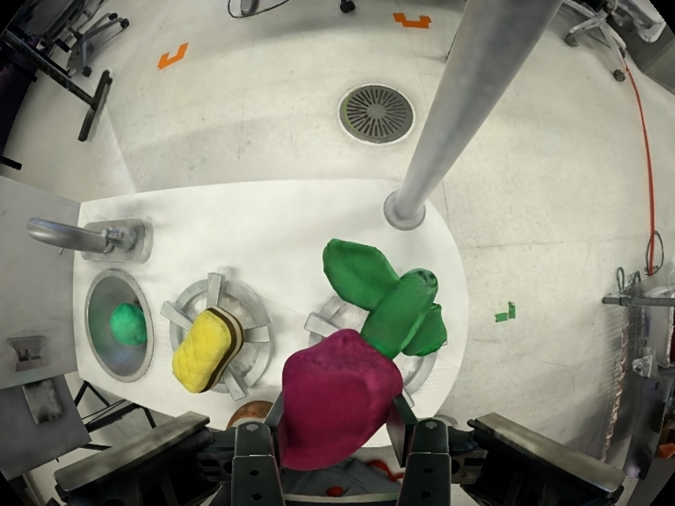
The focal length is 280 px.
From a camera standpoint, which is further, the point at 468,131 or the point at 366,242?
the point at 366,242

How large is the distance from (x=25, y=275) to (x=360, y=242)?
1.575 ft

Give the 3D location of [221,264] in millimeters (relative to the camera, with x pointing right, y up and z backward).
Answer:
(-129, -13, -291)

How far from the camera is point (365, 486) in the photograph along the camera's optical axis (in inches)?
23.55

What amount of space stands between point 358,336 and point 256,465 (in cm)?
7.4

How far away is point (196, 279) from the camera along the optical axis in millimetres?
292

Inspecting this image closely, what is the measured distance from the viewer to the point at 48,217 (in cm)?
25.7

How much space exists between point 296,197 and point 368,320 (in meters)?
0.204

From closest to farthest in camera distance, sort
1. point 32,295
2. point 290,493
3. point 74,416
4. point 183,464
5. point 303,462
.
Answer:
point 183,464 → point 303,462 → point 32,295 → point 74,416 → point 290,493

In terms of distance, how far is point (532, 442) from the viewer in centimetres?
5.3

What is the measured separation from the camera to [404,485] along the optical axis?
0.152 feet

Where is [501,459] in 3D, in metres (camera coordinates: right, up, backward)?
(0.056, -0.071, -0.065)

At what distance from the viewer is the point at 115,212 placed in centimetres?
31.4

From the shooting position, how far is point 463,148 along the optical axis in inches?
4.86

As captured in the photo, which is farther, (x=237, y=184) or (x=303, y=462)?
(x=237, y=184)

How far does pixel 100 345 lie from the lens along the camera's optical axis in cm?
30.5

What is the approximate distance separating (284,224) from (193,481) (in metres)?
0.252
